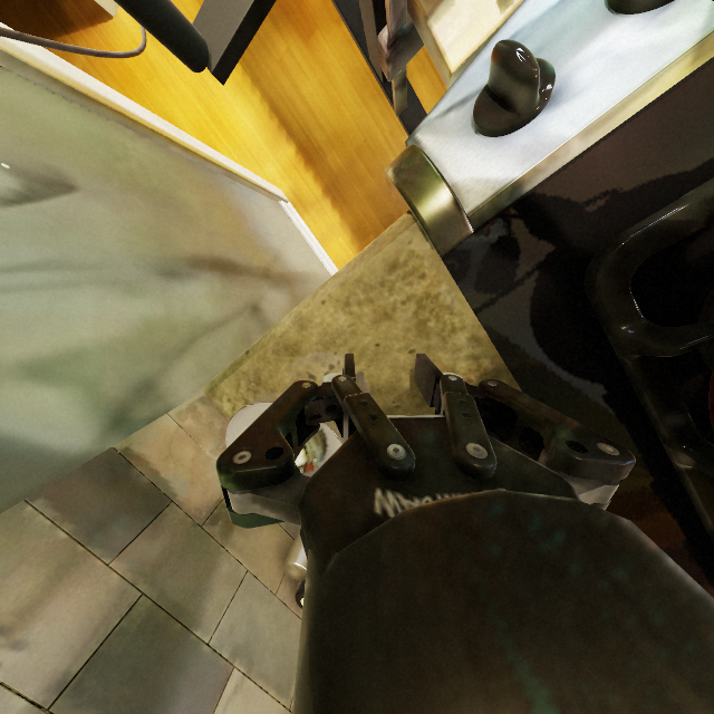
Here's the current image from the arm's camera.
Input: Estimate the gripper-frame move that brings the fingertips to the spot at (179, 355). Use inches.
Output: left 9.6 / down 1.7 / forward 5.2
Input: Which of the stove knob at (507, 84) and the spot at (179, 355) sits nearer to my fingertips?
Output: stove knob at (507, 84)
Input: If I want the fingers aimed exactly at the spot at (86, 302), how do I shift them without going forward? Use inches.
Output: left 12.0 / up 1.1
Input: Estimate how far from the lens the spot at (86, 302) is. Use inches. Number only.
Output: 9.8
